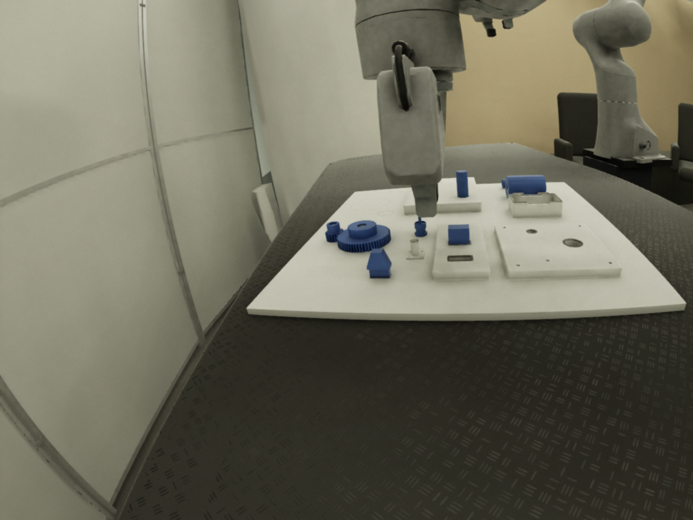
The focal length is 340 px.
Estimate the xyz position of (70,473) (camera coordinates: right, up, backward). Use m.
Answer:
(-0.764, -0.590, -0.597)

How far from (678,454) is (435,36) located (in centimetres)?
30.1

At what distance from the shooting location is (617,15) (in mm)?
441

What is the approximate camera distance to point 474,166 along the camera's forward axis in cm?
72.5

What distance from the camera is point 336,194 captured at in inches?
25.87

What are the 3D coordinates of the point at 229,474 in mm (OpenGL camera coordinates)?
(-62, -114, -151)

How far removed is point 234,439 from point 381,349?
0.377 feet

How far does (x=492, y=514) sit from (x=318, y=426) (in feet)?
0.346

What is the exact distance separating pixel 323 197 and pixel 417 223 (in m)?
0.307

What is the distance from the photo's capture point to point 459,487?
0.128m

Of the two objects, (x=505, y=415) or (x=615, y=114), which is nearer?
(x=505, y=415)

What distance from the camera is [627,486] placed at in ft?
0.315

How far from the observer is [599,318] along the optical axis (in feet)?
0.678

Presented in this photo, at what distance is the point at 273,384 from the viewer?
0.215 metres

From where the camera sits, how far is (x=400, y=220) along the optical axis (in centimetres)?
44.4

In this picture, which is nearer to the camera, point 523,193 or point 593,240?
point 593,240

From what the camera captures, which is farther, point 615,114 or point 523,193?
point 615,114
